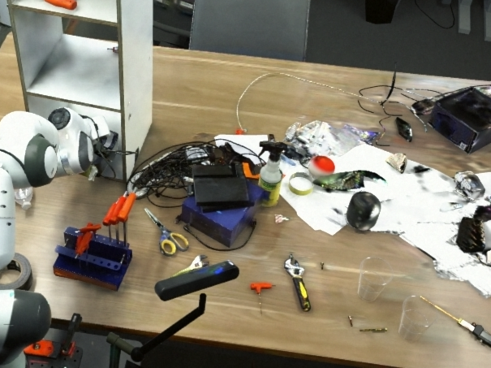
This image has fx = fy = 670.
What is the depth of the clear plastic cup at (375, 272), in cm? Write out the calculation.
Physical size ~ 11.7 cm
Opposite edges: (374, 299), (377, 257)
Size in the image = sqrt((377 - 374)**2 + (299 - 257)**2) = 42 px
Distance = focal length * physical size / size in the image = 670 * 11.7 / 42 = 186.6 cm
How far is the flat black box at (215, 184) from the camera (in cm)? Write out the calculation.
Physical size ~ 15.4 cm
Opposite edges: (193, 185), (245, 184)
Size in the image = sqrt((245 - 193)**2 + (185 - 184)**2) = 52 px
Distance = focal length * physical size / size in the image = 670 * 15.4 / 52 = 198.4 cm
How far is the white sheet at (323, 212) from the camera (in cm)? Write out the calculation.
Physical size ~ 20.9 cm
Opposite edges: (282, 196), (346, 222)
Size in the image = sqrt((346 - 282)**2 + (222 - 196)**2) = 69 px
Distance = focal length * physical size / size in the image = 670 * 20.9 / 69 = 202.9 cm
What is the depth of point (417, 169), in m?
2.219
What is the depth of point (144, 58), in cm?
203.4
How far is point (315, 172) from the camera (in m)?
2.141
